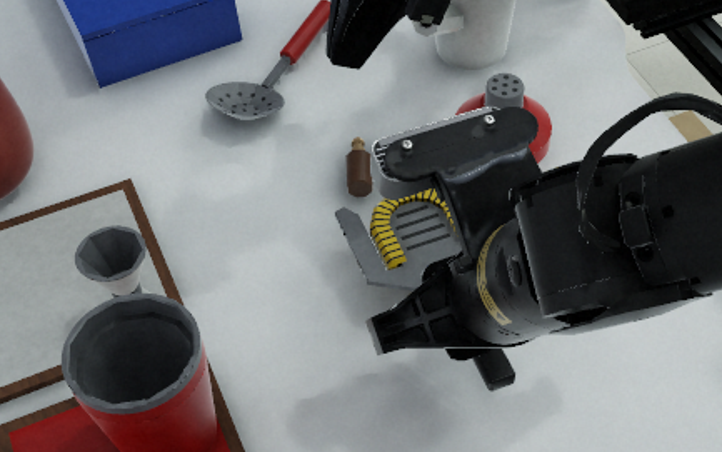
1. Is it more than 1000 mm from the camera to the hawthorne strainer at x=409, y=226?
no
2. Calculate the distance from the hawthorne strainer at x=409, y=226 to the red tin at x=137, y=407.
Close to 221 mm.
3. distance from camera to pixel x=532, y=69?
Approximately 797 mm.
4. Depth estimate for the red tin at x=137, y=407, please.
That's 514 mm.
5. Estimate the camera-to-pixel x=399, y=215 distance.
About 661 mm from the camera.
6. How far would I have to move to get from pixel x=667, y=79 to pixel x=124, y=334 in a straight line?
About 1503 mm.
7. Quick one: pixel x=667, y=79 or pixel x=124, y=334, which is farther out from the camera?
I'd go with pixel x=667, y=79.
